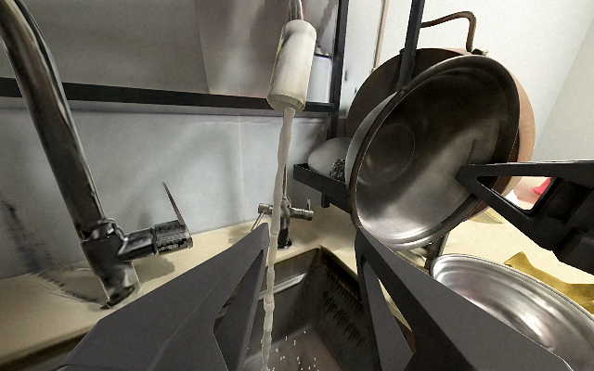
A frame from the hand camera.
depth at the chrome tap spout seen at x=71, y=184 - 19.9 centimeters
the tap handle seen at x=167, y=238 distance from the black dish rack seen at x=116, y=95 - 20.4 centimeters
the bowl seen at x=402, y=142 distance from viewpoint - 19.6 centimeters
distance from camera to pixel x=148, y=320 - 4.3 centimeters
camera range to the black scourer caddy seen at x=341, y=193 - 33.5 centimeters
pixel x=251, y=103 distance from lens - 36.0 centimeters
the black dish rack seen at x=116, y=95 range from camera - 26.7 centimeters
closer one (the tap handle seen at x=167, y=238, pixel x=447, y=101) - Pixel x=447, y=101
